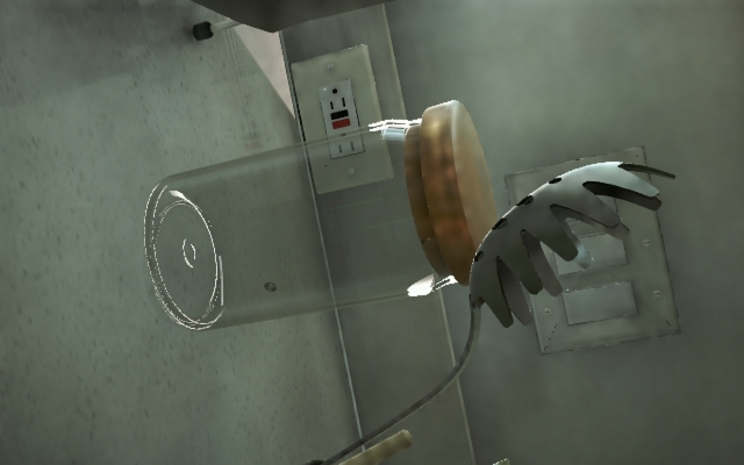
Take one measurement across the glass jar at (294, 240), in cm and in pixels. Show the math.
Actual size ~ 10.6 cm
Opposite edges: (275, 149), (310, 312)
Size in the image = sqrt((310 - 275)**2 + (312 - 149)**2) = 167 px
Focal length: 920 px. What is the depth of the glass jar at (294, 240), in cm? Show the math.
Depth = focal length * actual size / size in the image = 920 * 10.6 / 167 = 58.4 cm
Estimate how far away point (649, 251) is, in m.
0.815
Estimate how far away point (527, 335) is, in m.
0.855
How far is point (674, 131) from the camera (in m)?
0.808
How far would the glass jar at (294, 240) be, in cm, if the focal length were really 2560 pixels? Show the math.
Depth = focal length * actual size / size in the image = 2560 * 10.6 / 167 = 162.5 cm
